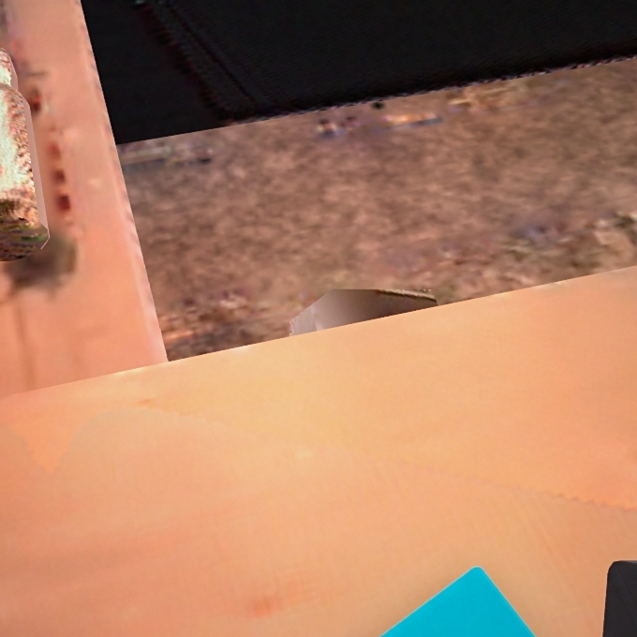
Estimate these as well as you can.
(1) So is the screwdriver near (11, 153) left of the fingers, or right of them? Reply in plain English.
Solution: Left, no doubt.
(2) How should I move — left/right, up/down — so the gripper aims at the spot at pixel (405, 634)? Round it. Reply in plain English.
Solution: The move is 0.03 m right and 0.06 m down.
(3) If I'm looking through this camera, how far away is the screwdriver near (11, 153)? Round it. Reply in plain English.
Solution: I'd estimate 0.27 m.
